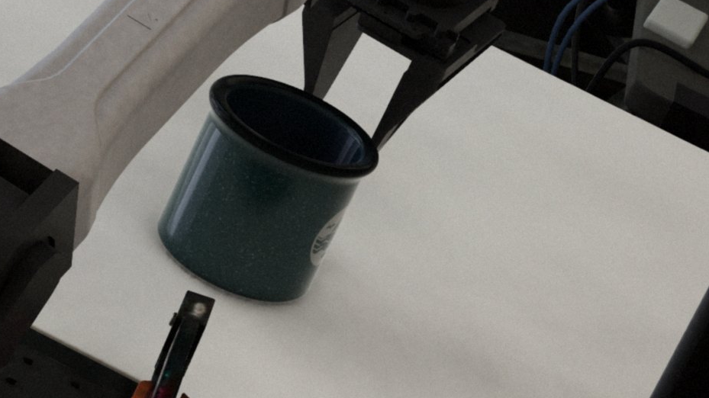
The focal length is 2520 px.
### Let's figure out how wide the dark teal mug at pixel (236, 205) is. Measure in m.
0.10 m

